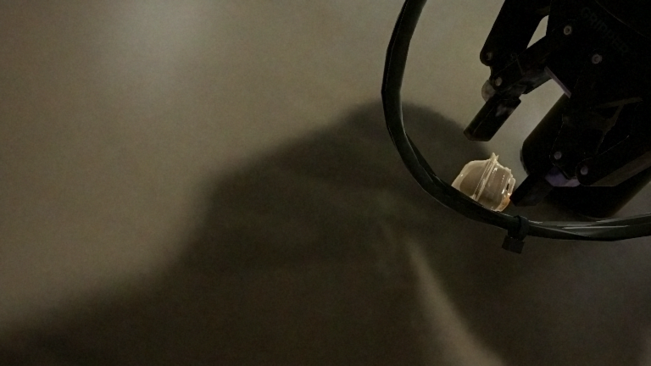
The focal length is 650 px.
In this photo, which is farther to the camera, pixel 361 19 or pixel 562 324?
pixel 361 19

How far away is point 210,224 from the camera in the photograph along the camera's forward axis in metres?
0.328

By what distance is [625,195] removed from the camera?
0.475 meters

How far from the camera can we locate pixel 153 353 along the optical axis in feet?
0.872

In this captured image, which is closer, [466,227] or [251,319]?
[251,319]

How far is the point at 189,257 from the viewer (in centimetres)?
30.8

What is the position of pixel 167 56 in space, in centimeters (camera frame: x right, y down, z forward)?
(-10.1, -8.1, 41.3)

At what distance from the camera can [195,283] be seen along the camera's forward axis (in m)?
0.299

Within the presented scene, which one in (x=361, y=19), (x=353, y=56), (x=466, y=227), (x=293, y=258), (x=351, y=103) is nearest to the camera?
(x=293, y=258)

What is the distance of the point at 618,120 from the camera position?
17.33 inches

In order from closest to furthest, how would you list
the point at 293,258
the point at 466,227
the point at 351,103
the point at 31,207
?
the point at 31,207 → the point at 293,258 → the point at 466,227 → the point at 351,103

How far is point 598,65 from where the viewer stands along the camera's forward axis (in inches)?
13.50

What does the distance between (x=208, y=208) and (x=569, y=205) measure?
28.4cm

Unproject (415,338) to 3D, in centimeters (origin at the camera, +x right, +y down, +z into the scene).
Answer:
(4.6, 8.0, 33.3)

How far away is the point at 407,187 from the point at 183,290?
18.0 centimetres

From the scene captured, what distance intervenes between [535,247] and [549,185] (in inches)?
2.33

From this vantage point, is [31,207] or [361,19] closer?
[31,207]

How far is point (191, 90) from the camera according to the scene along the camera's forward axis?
39.8cm

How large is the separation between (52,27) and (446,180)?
270 millimetres

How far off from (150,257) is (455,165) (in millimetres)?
247

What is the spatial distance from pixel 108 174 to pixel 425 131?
245 millimetres

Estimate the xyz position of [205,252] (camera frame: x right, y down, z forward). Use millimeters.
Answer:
(-58, 34, 314)

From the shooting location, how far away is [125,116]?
358 millimetres
